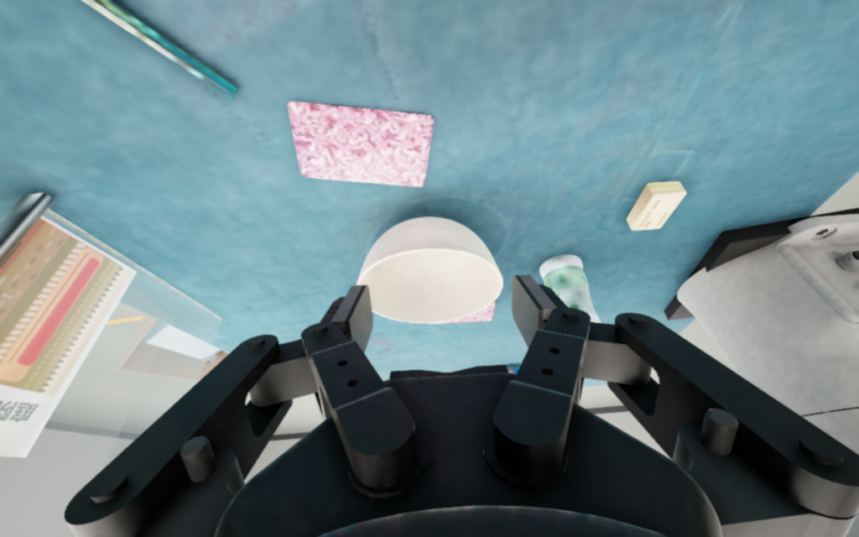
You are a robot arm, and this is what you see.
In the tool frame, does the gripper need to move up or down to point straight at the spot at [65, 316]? down
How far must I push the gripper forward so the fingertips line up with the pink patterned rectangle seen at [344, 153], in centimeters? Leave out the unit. 9.2
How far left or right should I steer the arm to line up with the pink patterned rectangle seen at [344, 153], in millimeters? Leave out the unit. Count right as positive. -61
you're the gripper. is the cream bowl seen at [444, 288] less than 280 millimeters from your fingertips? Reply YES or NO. YES
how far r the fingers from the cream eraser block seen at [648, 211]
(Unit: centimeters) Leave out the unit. 20.7
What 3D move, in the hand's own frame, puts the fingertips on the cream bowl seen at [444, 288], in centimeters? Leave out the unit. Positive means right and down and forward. 0.9, 6.0, 15.7
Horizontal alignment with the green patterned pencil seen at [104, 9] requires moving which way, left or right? left
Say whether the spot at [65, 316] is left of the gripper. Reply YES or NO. YES
